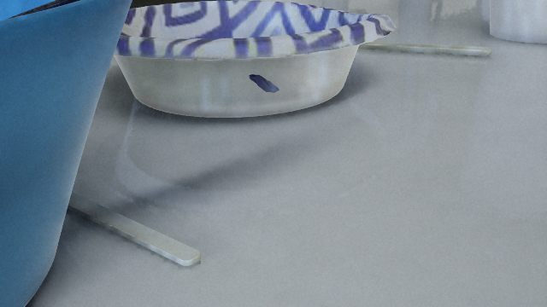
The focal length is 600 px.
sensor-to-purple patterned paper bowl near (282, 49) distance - 22 centimetres.
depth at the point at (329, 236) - 16 centimetres.
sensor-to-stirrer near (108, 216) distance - 17 centimetres.
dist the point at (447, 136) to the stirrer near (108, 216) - 13 centimetres.
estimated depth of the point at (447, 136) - 22 centimetres.
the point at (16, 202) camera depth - 10 centimetres.
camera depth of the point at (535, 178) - 19 centimetres.
